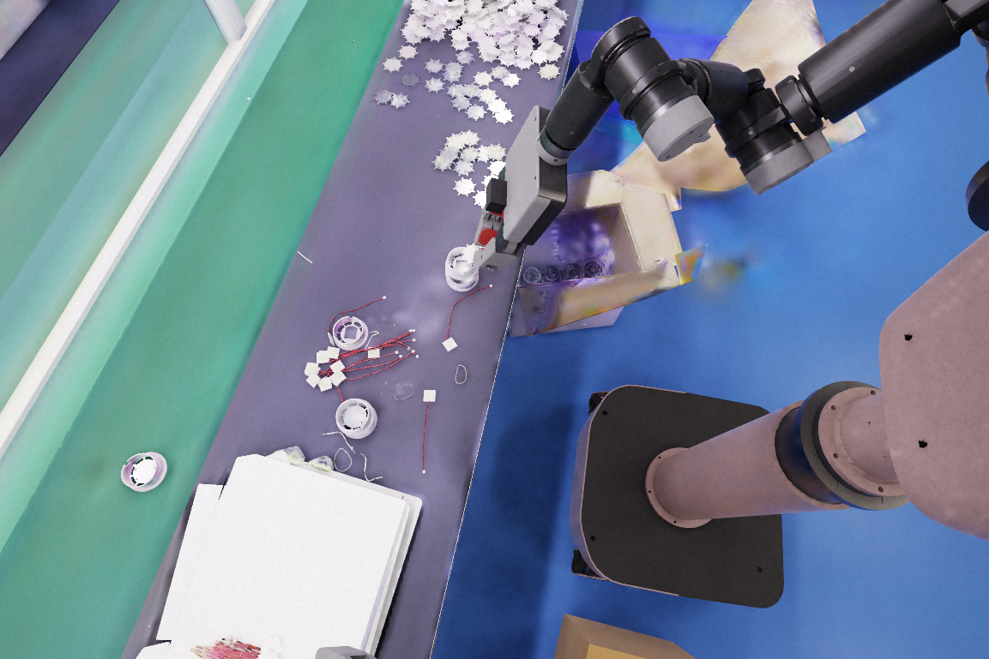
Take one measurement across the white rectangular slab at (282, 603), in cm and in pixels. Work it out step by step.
Physical size ~ 24.2 cm
Opposite edges: (194, 574), (365, 631)
Size in pixels = sqrt((365 - 194)**2 + (631 - 574)**2) = 180 px
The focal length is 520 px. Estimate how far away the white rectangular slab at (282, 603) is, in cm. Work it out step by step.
Depth = focal length * physical size / size in pixels = 520 * 24.2 / 180 = 69.9 cm
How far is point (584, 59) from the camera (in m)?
2.023
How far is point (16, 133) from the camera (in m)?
1.008
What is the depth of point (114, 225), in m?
0.942
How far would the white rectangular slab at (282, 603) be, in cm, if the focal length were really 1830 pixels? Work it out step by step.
Depth = focal length * physical size / size in pixels = 1830 * 24.2 / 180 = 246.0 cm
